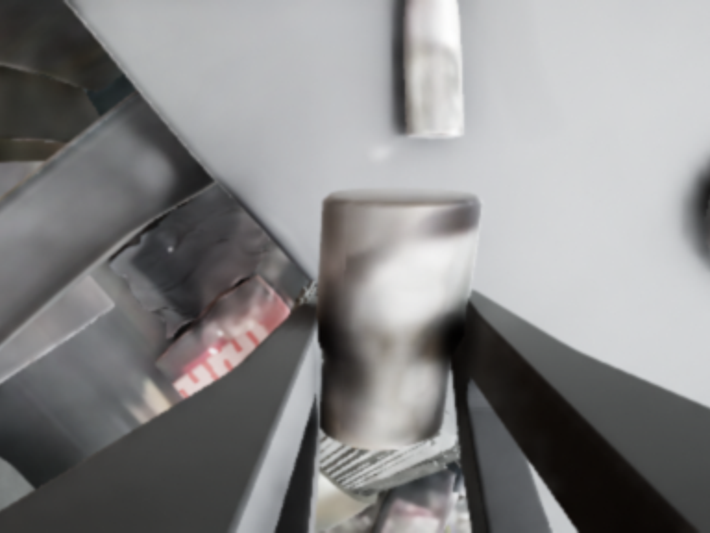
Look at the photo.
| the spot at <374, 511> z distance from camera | 0.745 m |
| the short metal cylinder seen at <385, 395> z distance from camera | 0.096 m |
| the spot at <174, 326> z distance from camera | 0.689 m |
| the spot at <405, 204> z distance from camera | 0.086 m |
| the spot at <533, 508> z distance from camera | 0.089 m |
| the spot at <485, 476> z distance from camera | 0.092 m |
